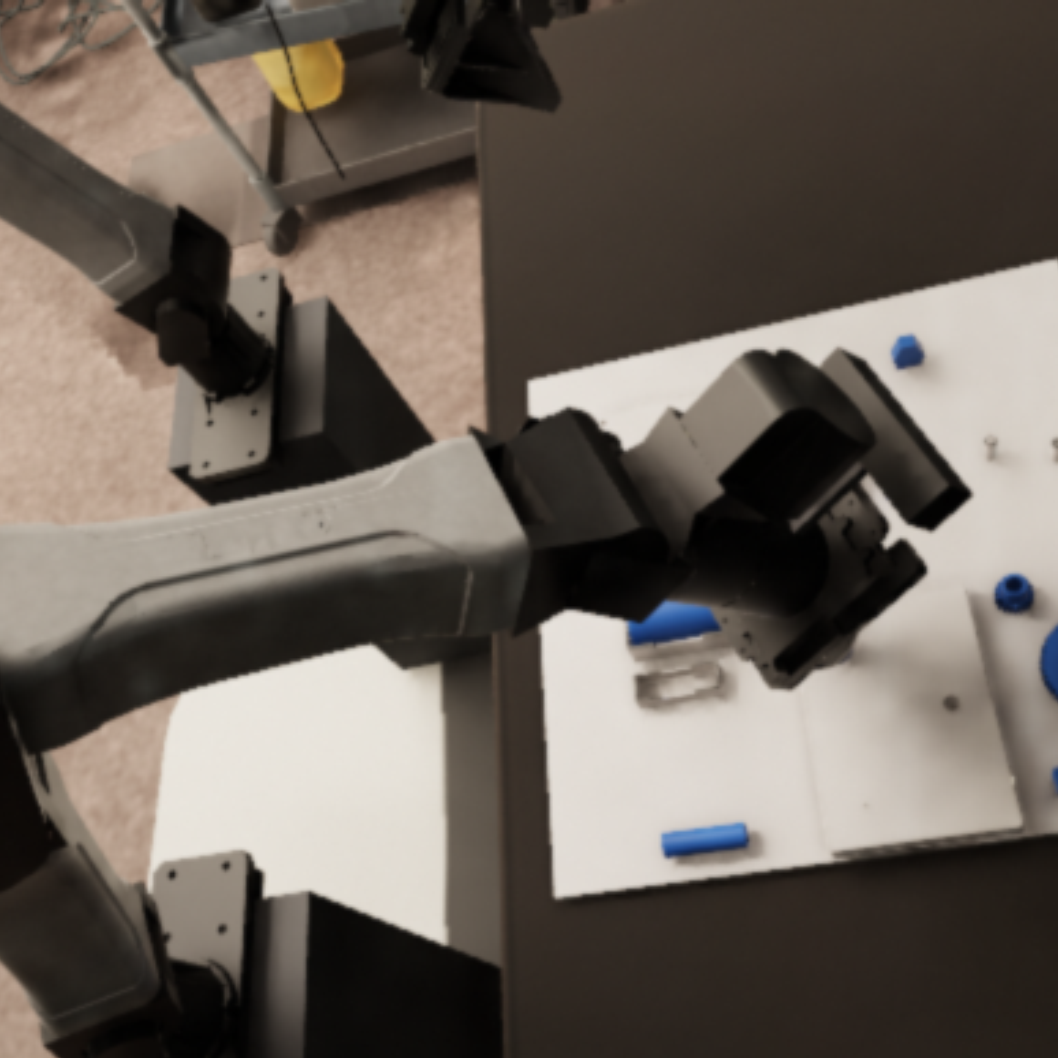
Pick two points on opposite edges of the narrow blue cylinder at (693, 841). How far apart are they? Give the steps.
True span ≈ 5.1 cm
Edges: (662, 845), (749, 834)
Span in the image = √((749 - 662)² + (845 - 834)²) = 88 px
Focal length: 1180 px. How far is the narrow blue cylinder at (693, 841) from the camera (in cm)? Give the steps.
Distance = focal length · true span / span in the image = 1180 · 5.1 / 88 = 68.4 cm
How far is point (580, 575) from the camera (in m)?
0.457
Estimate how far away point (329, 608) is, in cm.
41.9
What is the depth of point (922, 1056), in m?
0.622
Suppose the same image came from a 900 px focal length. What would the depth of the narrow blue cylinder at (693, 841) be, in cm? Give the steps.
Distance = focal length · true span / span in the image = 900 · 5.1 / 88 = 52.2 cm
